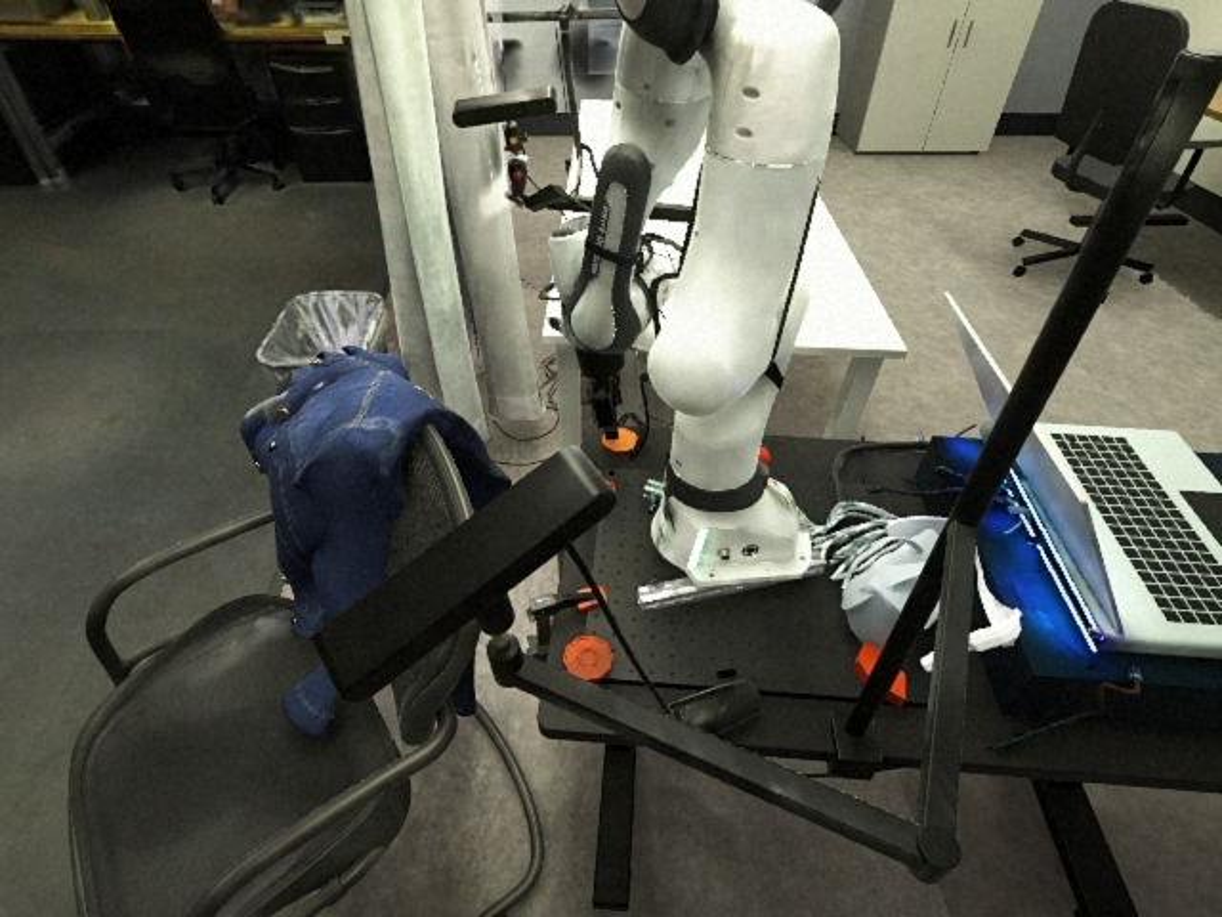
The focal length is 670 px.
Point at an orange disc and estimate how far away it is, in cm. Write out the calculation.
Pixel: (592, 660)
Endpoints: (563, 659), (612, 659)
Size in the image = 612 - 563 = 49 px
Physical size: about 6.2 cm
Distance = focal length * physical size / size in the image = 670 * 6.2 / 49 = 84.8 cm
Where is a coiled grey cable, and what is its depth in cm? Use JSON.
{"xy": [869, 526], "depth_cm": 99.2}
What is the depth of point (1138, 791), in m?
1.484
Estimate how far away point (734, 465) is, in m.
0.804
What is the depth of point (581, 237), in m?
0.890
